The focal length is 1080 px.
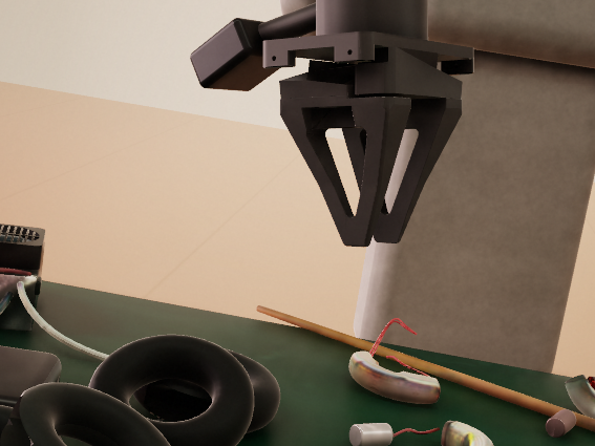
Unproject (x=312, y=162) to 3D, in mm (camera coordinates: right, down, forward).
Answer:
(7, -31, 542)

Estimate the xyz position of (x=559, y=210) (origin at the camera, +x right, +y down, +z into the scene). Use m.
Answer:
(0.214, -0.010, 0.882)

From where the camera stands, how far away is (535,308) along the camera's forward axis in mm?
900

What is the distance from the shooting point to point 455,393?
606mm

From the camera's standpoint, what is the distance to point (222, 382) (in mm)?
473

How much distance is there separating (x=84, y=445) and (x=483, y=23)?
1.599 ft

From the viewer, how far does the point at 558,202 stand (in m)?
0.880

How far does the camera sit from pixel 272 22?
58.0cm

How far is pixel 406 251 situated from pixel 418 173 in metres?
0.339

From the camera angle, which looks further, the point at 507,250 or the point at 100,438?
the point at 507,250

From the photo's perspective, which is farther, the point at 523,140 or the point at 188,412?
the point at 523,140

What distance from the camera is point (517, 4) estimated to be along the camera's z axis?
32.07 inches

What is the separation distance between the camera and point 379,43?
495 mm

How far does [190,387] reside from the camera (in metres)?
0.490

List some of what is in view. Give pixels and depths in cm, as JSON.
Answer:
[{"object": "white curved tube", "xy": [421, 387], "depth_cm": 57.3}, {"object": "black ring", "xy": [155, 356], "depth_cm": 48.6}, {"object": "cable", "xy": [64, 338], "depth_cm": 56.6}, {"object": "cylinder", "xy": [566, 421], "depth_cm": 56.2}, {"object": "long wooden stick", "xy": [498, 393], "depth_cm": 60.4}]

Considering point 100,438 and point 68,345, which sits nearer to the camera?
point 100,438

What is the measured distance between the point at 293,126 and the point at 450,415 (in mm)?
174

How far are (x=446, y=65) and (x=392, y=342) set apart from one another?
14.81 inches
